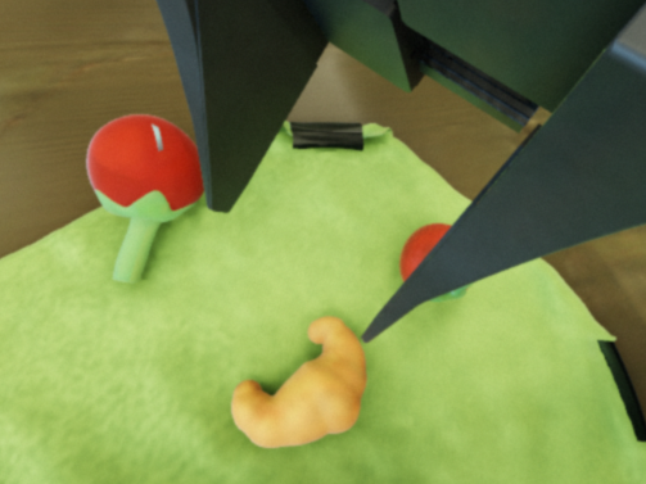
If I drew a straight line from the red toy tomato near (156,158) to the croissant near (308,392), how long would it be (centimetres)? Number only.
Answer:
11.7
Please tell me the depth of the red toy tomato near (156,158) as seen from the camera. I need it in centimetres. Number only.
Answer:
16.6
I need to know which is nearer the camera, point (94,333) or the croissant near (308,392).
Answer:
croissant near (308,392)
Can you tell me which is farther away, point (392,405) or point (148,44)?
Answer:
point (148,44)
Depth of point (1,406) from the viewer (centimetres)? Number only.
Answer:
16.1
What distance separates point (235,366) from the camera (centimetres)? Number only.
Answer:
17.7
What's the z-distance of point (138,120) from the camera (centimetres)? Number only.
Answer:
17.2
